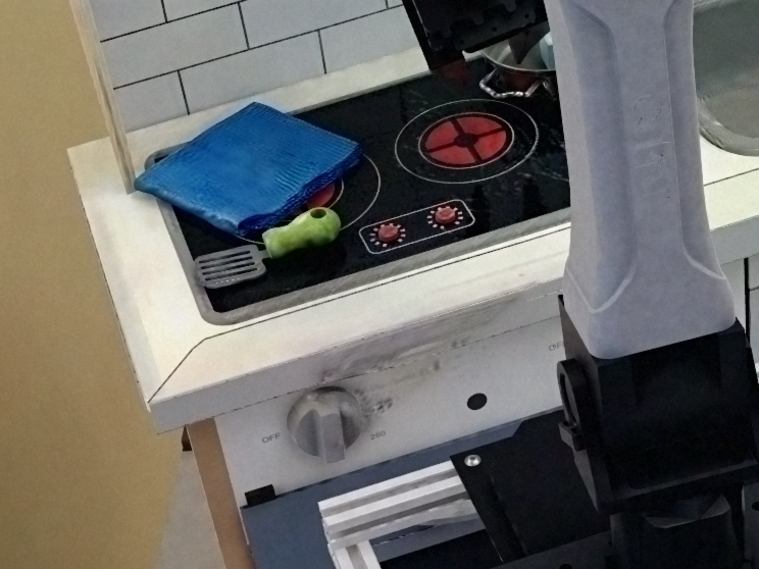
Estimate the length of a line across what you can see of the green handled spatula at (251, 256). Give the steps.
Real size ~ 9.1 cm
Opposite edges: (199, 279), (339, 220)
Size in the image = sqrt((339 - 199)**2 + (279 - 220)**2) = 152 px
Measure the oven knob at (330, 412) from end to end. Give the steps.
Real size ~ 4.6 cm
Opposite edges: (305, 452), (346, 388)
Size in the image = sqrt((346 - 305)**2 + (452 - 388)**2) = 76 px
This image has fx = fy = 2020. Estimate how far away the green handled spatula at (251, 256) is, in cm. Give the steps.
Distance from the camera = focal length * real size / size in the image = 2020 * 9.1 / 152 = 120.9 cm
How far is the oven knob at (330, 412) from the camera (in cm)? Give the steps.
Distance from the camera = focal length * real size / size in the image = 2020 * 4.6 / 76 = 122.3 cm
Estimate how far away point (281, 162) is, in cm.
128.8
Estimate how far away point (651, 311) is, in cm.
85.8
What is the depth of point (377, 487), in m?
1.080
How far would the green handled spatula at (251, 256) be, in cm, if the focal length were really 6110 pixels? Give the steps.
Distance from the camera = focal length * real size / size in the image = 6110 * 9.1 / 152 = 365.8 cm
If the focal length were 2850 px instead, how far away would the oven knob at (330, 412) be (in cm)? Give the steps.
Distance from the camera = focal length * real size / size in the image = 2850 * 4.6 / 76 = 172.5 cm
